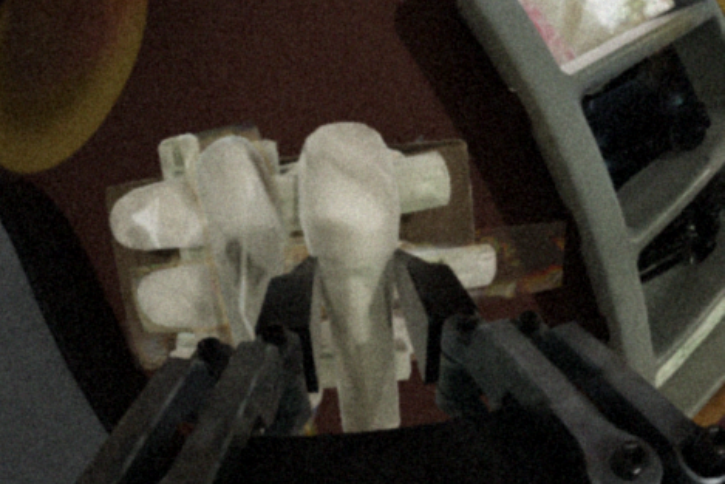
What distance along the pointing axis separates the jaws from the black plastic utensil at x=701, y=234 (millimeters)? 90
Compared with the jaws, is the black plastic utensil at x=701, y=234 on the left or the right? right
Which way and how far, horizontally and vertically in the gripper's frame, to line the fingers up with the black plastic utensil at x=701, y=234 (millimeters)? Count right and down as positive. (359, 25)
